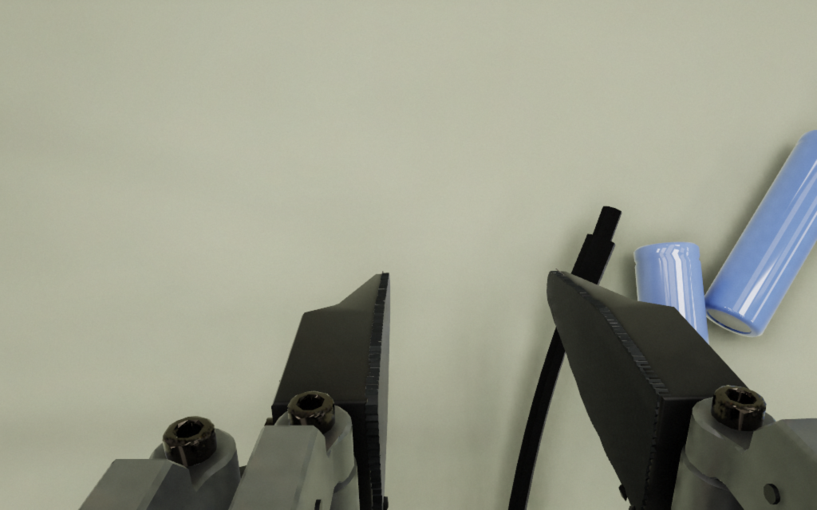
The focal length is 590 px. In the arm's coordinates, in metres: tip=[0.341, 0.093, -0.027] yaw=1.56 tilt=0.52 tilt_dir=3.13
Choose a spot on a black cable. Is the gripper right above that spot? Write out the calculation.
Black cable: at (547, 372)
Where the gripper would land: (450, 301)
Gap right in the picture ≈ 0.025 m
Gap up in the picture ≈ -0.021 m
Picture right, in the arm's axes = (cos(yaw), sin(yaw)) = (cos(1.56), sin(1.56)) = (0.011, 1.000)
Picture up, in the arm's axes = (-sin(yaw), cos(yaw)) = (-1.000, 0.011)
Move = gap right * picture right + gap up * picture up = 0.025 * (0.011, 1.000) + (-0.021) * (-1.000, 0.011) = (0.021, 0.025) m
Target = tip + move = (0.341, 0.093) + (0.021, 0.025) = (0.362, 0.118) m
Distance to move = sqrt(0.021^2 + 0.025^2) = 0.033 m
Lined up (within 0.02 m)? 0.033 >= 0.02, so no
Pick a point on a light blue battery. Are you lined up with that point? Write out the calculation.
Light blue battery: at (773, 260)
Where the gripper would land: (450, 301)
Gap right in the picture ≈ 0.091 m
Gap up in the picture ≈ 0.008 m
Picture right, in the arm's axes = (cos(yaw), sin(yaw)) = (cos(1.56), sin(1.56)) = (0.011, 1.000)
Picture up, in the arm's axes = (-sin(yaw), cos(yaw)) = (-1.000, 0.011)
Move = gap right * picture right + gap up * picture up = 0.091 * (0.011, 1.000) + 0.008 * (-1.000, 0.011) = (-0.007, 0.091) m
Target = tip + move = (0.341, 0.093) + (-0.007, 0.091) = (0.334, 0.184) m
Distance to move = sqrt((-0.007)^2 + 0.091^2) = 0.091 m
Lined up (within 0.02 m)? 0.091 >= 0.02, so no
